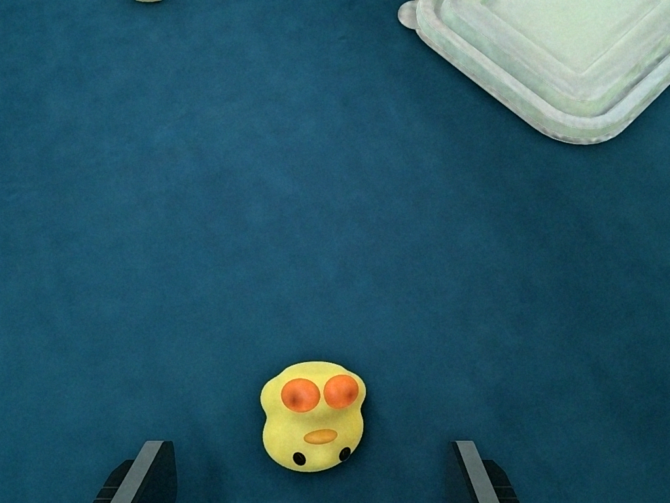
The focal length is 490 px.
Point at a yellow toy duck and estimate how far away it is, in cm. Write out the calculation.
Position in the image: (318, 390)
Edge pixels: (313, 361), (313, 471)
Apparent size = 471 - 361 = 110 px
True size ≈ 3.6 cm
Depth = focal length * true size / apparent size = 490 * 3.6 / 110 = 16.0 cm
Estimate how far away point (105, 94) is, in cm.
23.8
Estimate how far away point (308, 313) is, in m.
0.198
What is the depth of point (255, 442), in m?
0.180
